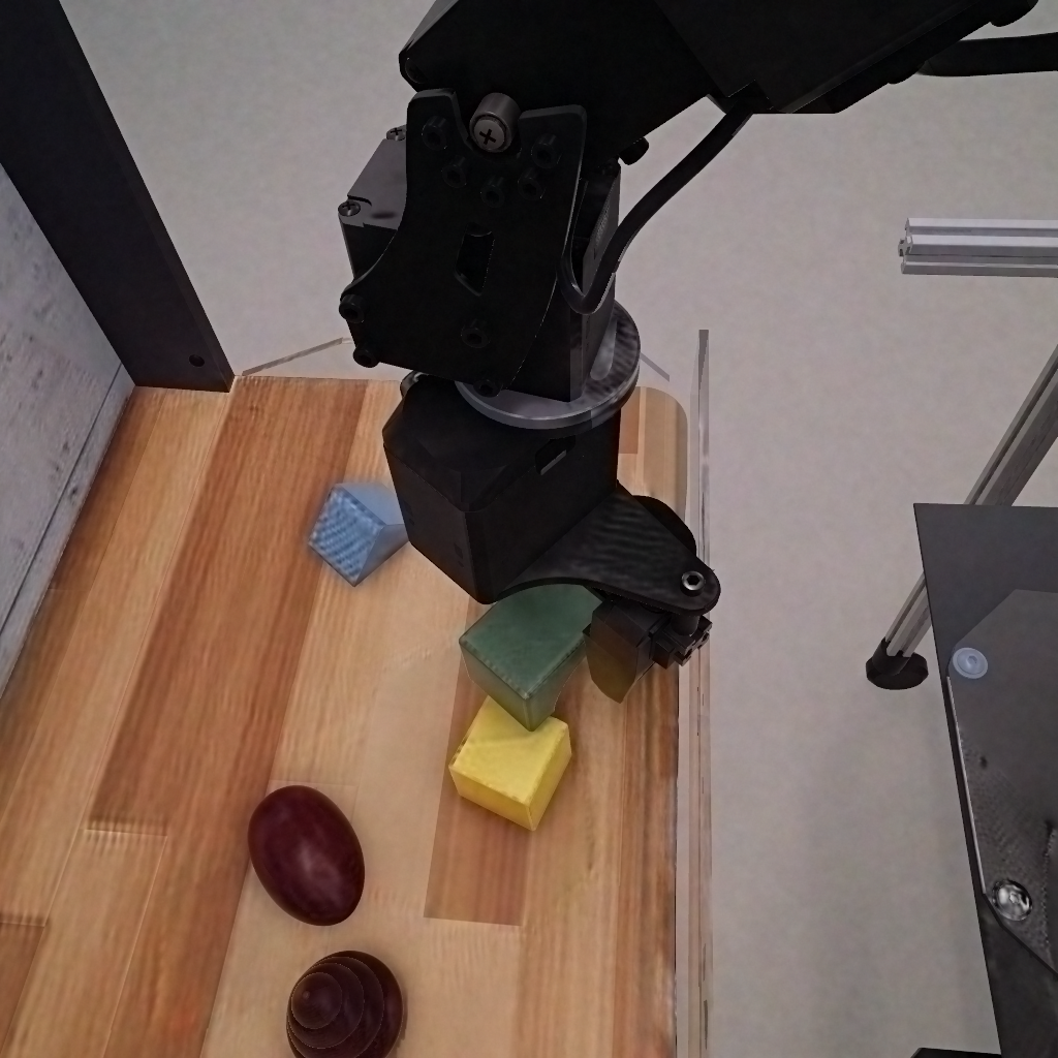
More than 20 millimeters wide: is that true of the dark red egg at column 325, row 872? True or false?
True
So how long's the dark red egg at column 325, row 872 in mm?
Approx. 47 millimeters
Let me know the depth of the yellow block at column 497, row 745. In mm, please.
Approx. 295 millimeters
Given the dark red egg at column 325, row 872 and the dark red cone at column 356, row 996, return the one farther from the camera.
The dark red egg
